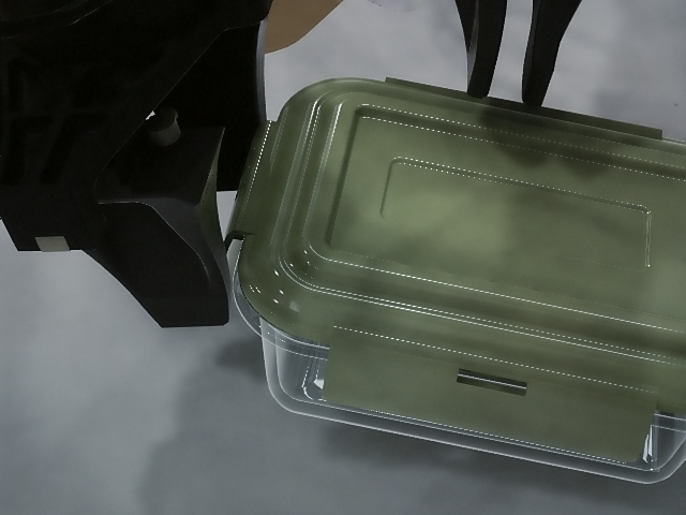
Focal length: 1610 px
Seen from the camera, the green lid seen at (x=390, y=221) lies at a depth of 429 millimetres.
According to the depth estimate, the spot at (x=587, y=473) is 454 millimetres from the camera.
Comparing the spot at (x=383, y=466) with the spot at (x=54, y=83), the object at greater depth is the spot at (x=383, y=466).
